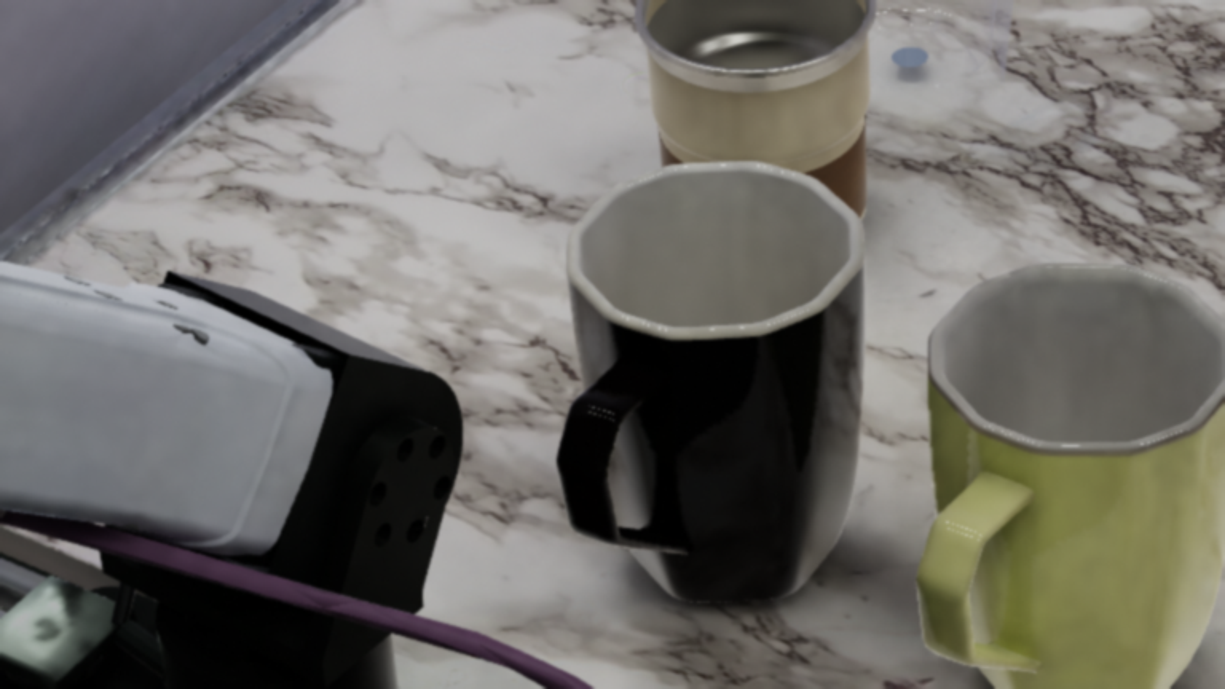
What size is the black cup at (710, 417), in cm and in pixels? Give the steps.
True size: about 12.9 cm
Opposite edges: (702, 602), (722, 162)
Size in the image = sqrt((722 - 702)^2 + (602 - 162)^2) = 440 px
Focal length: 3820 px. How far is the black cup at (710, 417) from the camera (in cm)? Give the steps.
Depth = focal length * true size / size in the image = 3820 * 12.9 / 440 = 112.0 cm
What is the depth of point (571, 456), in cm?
104.2
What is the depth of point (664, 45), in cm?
126.4
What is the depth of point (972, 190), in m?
1.290
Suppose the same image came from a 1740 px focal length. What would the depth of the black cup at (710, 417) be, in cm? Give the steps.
Depth = focal length * true size / size in the image = 1740 * 12.9 / 440 = 51.0 cm
